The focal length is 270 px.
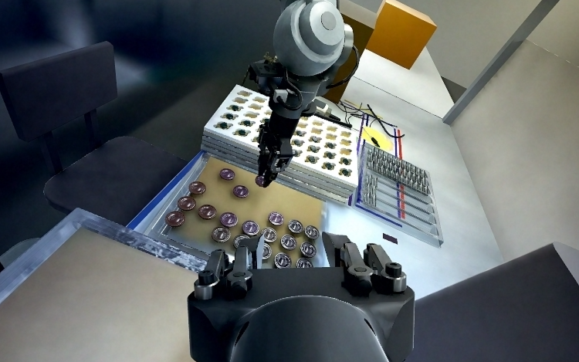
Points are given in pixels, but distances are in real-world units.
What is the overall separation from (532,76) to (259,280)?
1344mm

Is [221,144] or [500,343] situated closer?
[500,343]

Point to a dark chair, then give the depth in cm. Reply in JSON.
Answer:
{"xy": [86, 71], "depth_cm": 72.9}

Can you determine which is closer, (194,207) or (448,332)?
(448,332)

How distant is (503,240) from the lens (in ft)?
2.682

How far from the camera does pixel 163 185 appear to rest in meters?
0.918

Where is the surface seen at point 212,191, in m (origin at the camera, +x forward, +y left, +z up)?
(0.557, 0.156, -0.022)

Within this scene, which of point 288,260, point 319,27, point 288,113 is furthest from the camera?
point 288,260

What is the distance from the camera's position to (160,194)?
21.81 inches

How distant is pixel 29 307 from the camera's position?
28.0cm

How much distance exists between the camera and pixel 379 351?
0.072 meters

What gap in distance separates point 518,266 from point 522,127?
1.024m

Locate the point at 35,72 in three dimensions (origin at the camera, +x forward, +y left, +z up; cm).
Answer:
(60.8, 56.0, 23.9)

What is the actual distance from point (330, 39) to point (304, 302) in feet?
1.106

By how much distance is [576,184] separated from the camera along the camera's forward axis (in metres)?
0.687

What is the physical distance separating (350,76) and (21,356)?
0.496 m

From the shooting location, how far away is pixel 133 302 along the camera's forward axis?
0.313m

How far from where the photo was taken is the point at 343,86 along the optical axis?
1092 mm
